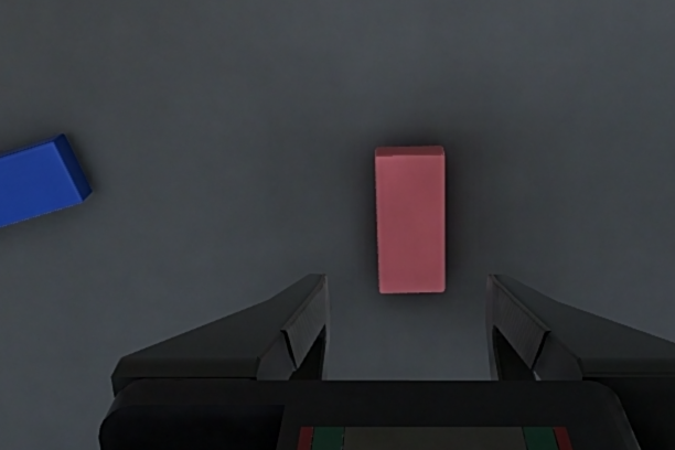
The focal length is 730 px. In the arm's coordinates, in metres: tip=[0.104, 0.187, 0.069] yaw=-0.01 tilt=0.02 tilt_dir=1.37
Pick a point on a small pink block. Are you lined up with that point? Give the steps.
Small pink block: at (405, 197)
Where the gripper would land: (405, 245)
Error right in the picture: about 0.000 m
Error up in the picture: about 0.015 m
Picture right, in the arm's axes = (cos(yaw), sin(yaw)) = (cos(-0.01), sin(-0.01)) = (1.000, -0.010)
Picture up, in the arm's axes = (-sin(yaw), cos(yaw)) = (0.010, 1.000)
Move = error right * picture right + error up * picture up = 0.000 * (1.000, -0.010) + 0.015 * (0.010, 1.000) = (0.000, 0.015) m
New position = tip + move = (0.104, 0.187) + (0.000, 0.015) = (0.104, 0.202) m
Distance to move = sqrt(0.000^2 + 0.015^2) = 0.015 m
Lined up (within 0.02 m)? 0.015 < 0.02, so yes
